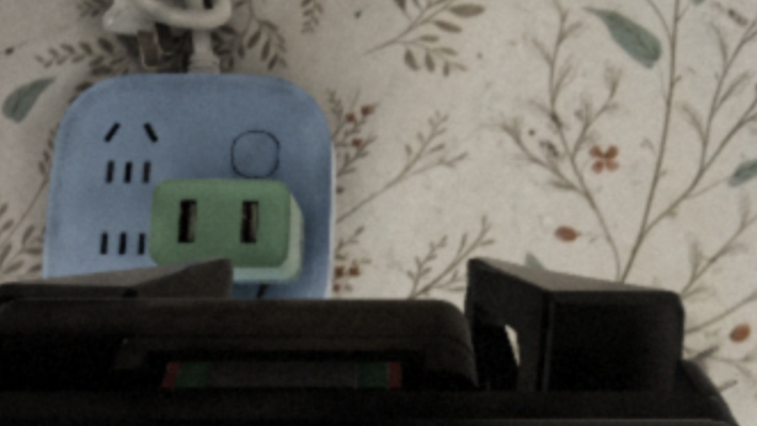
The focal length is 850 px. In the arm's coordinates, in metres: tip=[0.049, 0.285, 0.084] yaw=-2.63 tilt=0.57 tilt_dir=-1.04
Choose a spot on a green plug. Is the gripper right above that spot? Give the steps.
Green plug: pixel (211, 207)
Going straight down, the gripper lands at: (363, 316)
Gap right in the picture ≈ -0.043 m
Gap up in the picture ≈ 0.026 m
Picture right, in the arm's axes = (cos(yaw), sin(yaw)) = (cos(-2.63), sin(-2.63)) = (-0.872, -0.490)
Picture up, in the arm's axes = (-sin(yaw), cos(yaw)) = (0.490, -0.872)
Move = gap right · picture right + gap up · picture up = -0.043 · (-0.872, -0.490) + 0.026 · (0.490, -0.872) = (0.050, -0.002) m
New position = tip + move = (0.049, 0.285) + (0.050, -0.002) = (0.099, 0.283) m
Length of the move = √(0.050² + (-0.002)²) = 0.050 m
Lined up (within 0.02 m)? 0.050 ≥ 0.02, so no
